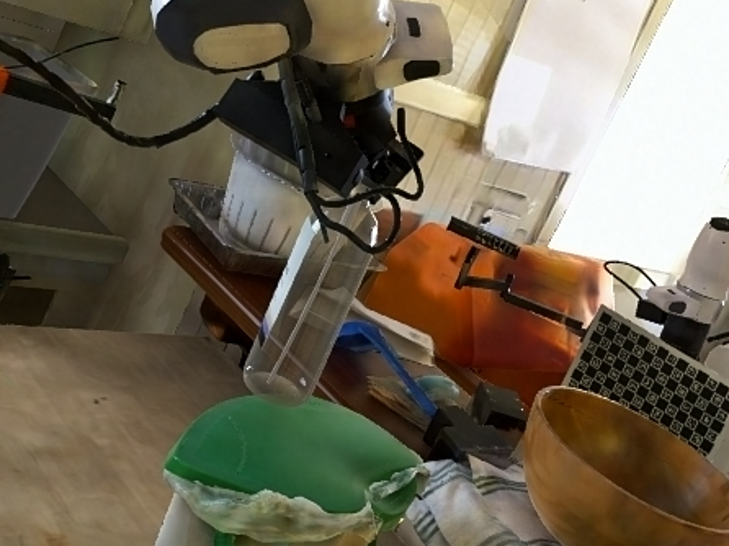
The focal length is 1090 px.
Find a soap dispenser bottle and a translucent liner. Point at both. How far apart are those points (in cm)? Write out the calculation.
Soap dispenser bottle: pixel (288, 365), depth ≈ 101.3 cm
Translucent liner: pixel (281, 520), depth ≈ 95.1 cm
Difference across the image ≈ 12.3 cm
Depth difference = 101.3 − 95.1 = 6.2 cm
Total distance = √(difference across the image² + depth difference²) = √(12.3² + 6.2²) = 13.8 cm
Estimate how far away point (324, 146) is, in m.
0.847
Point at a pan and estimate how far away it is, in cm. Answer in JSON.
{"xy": [193, 196], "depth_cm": 176.2}
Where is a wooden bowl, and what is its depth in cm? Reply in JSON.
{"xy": [692, 510], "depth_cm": 134.3}
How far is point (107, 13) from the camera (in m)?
2.001
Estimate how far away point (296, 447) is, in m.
1.055
